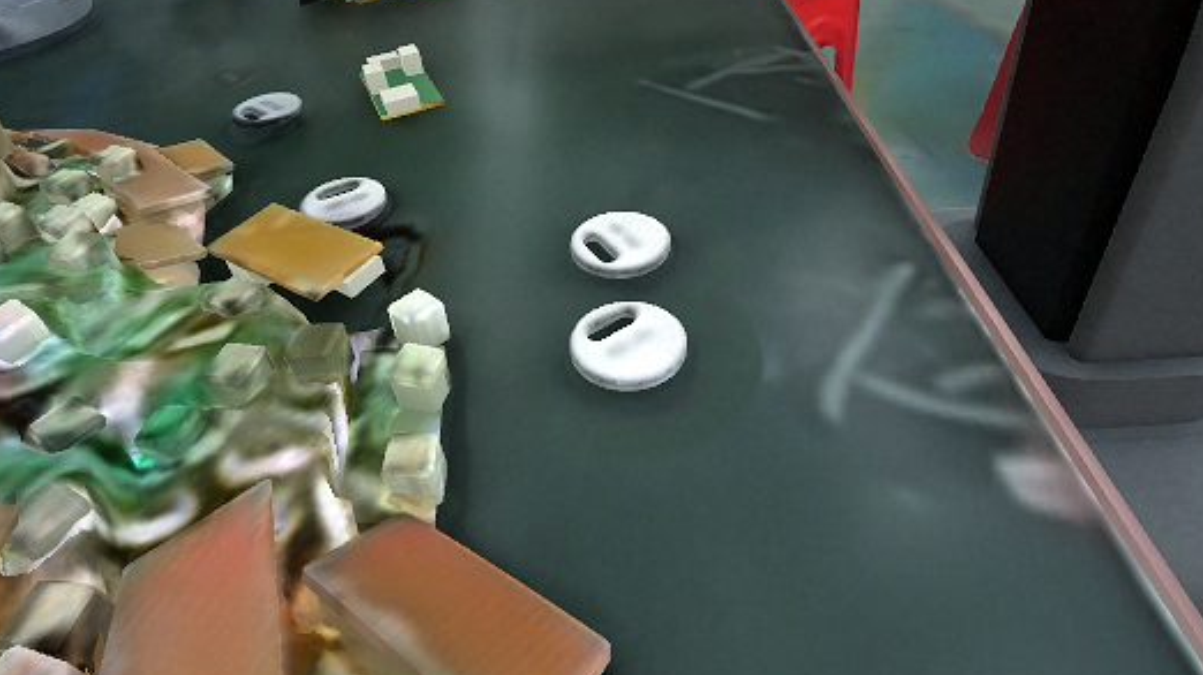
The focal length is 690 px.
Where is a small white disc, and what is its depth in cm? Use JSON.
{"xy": [657, 330], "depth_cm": 10.3}
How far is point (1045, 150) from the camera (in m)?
0.56
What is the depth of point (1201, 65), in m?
0.41
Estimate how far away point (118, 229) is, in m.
0.13
